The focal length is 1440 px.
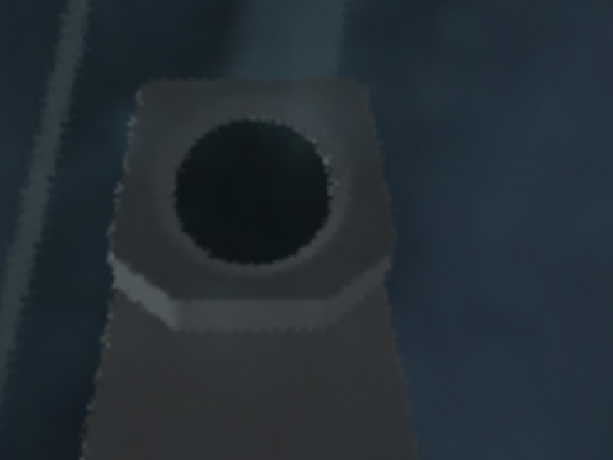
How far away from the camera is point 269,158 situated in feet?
0.26

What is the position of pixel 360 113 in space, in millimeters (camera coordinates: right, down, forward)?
(3, -7, 81)

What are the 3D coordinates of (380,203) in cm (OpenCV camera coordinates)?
(0.4, -0.1, 8.0)

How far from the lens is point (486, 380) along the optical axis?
3.08 inches

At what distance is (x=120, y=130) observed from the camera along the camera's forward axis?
0.262 ft

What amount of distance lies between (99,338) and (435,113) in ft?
0.07

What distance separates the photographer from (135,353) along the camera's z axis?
0.08 metres

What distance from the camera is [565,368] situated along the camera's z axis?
0.08m

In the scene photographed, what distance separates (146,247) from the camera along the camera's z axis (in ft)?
0.26

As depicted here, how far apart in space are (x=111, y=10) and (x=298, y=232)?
17 millimetres

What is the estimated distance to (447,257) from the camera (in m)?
0.08

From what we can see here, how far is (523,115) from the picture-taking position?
0.267 feet

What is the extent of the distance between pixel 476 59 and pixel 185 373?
2.4 cm

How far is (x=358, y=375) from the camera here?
0.08m

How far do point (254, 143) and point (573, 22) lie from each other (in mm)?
20

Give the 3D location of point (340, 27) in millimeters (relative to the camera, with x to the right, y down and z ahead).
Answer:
(2, -12, 82)
